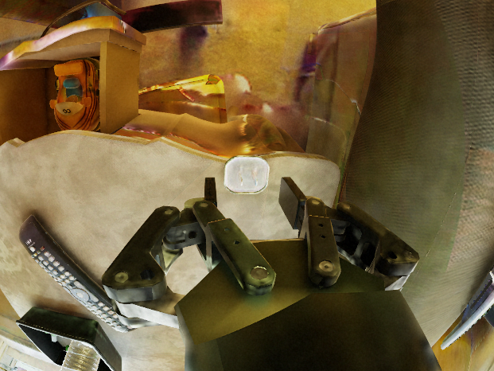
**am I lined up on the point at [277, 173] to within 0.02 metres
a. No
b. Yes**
a

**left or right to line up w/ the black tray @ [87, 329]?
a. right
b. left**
b

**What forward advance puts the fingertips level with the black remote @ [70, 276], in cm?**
1.6 centimetres.

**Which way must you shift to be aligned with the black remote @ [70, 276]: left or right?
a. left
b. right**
a

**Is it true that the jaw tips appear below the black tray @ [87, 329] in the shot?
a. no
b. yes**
a

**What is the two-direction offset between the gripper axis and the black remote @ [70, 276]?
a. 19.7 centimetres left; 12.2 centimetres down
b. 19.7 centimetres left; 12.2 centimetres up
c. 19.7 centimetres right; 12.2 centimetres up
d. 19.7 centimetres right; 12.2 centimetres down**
a

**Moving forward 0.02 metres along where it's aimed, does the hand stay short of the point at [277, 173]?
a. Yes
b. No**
a

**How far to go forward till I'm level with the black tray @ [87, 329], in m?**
0.013 metres.

